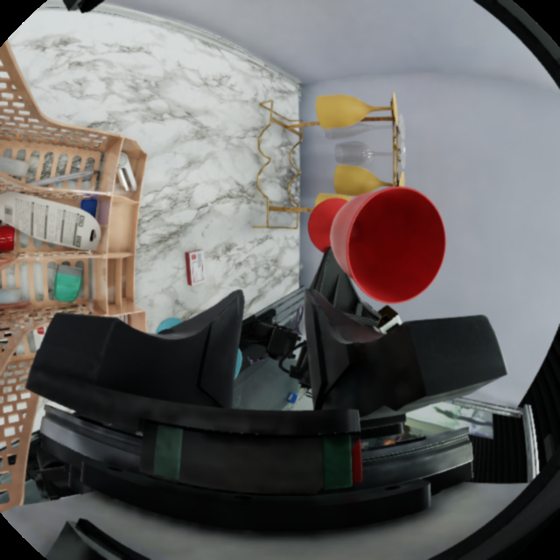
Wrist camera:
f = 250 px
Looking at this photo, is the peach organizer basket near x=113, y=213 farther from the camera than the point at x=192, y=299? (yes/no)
no
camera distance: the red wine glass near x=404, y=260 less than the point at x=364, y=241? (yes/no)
yes
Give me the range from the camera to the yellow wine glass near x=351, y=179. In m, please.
0.56
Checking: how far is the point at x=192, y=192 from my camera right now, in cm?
46
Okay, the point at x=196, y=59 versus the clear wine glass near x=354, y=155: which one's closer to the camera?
point at x=196, y=59
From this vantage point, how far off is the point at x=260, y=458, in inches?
1
